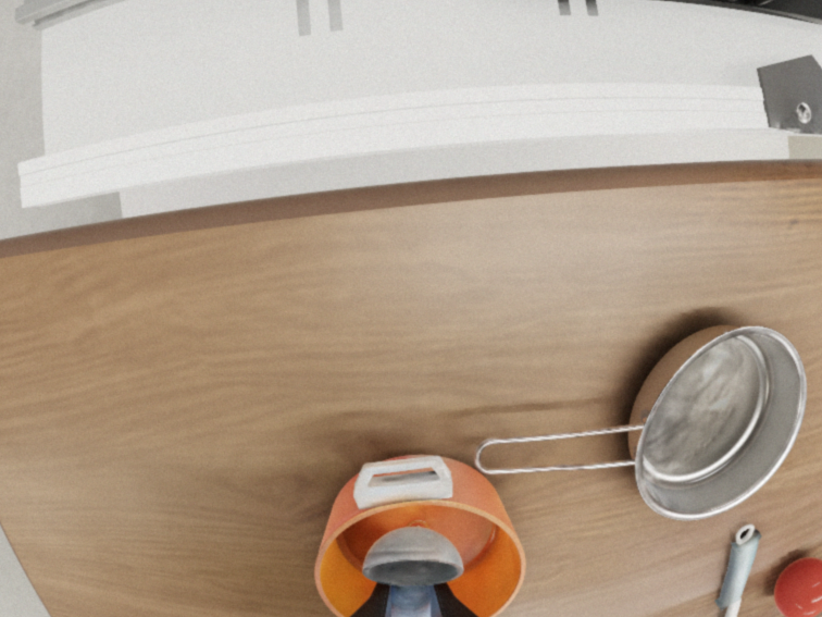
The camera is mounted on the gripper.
In image space from the wrist cam, does the gripper go up or down toward the red ball? Use a full sentence.
Answer:
To aim directly at the red ball, the end effector must shift, in its own camera frame, down.
Calculate the end-effector-frame translation, excluding approach, that aligns the gripper with the silver container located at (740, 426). Use a full sentence.
Answer:
The in-plane displacement between the gripper axis and the silver container amounts to 169 mm right and 51 mm up.
How far should the hand move laterally to line up with the red ball? Use a full sentence.
Answer:
With respect to the gripper tips, the lateral displacement of the red ball is 255 mm right.
In the direction the fingers point, how far is the red ball ahead of the jaws? Use a full sentence.
Answer:
Along the tool axis, the red ball sits beyond the tool tip by 24 mm.
remaining gripper advance to the silver container? Use a full sentence.
Answer:
In the gripper's forward direction, the gap from the tips to the silver container measures 17 mm.
